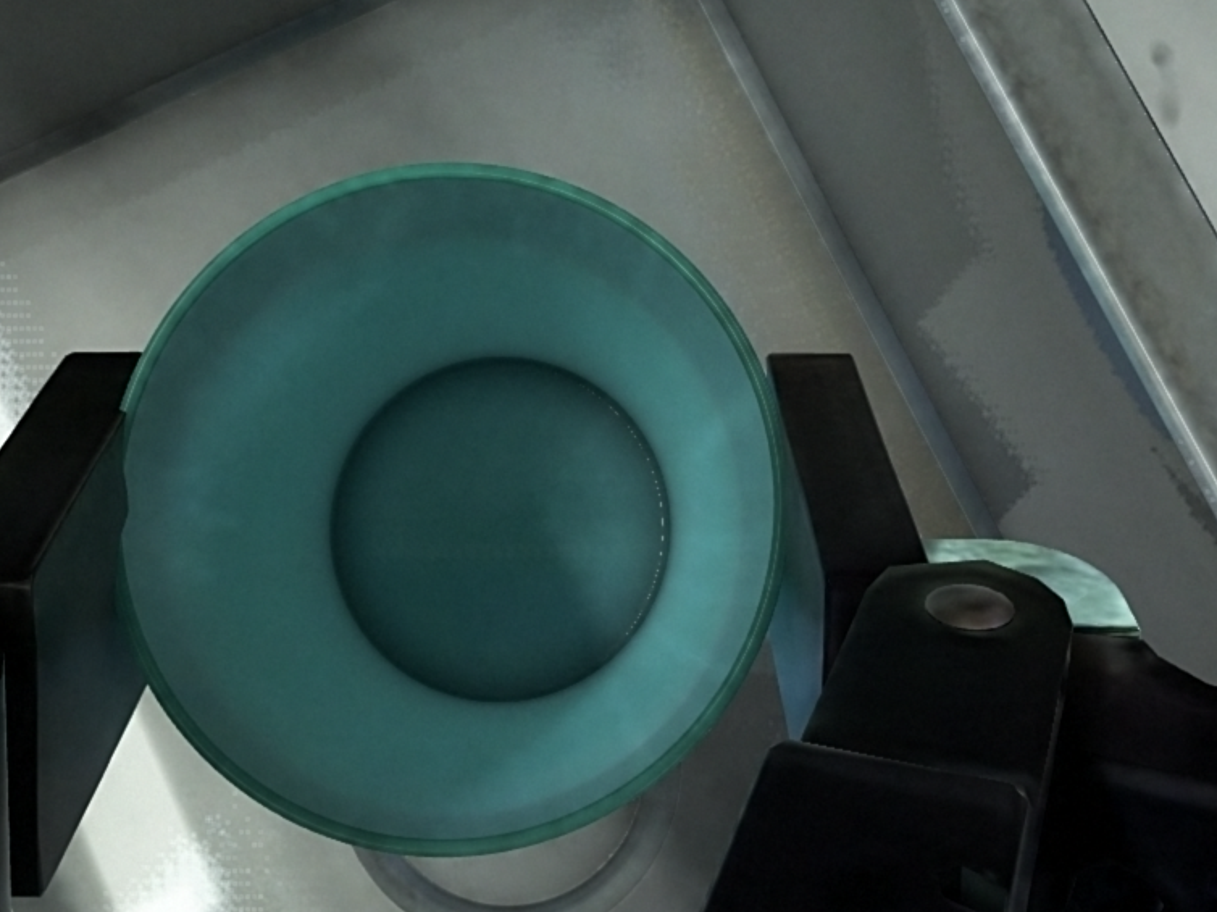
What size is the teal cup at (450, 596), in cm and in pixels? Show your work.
Actual size ~ 4.8 cm
Edge pixels: (450, 163), (450, 857)
Size in the image = 857 - 163 = 694 px
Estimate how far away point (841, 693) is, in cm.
9.3
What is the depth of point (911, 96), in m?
0.213
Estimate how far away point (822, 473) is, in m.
0.122
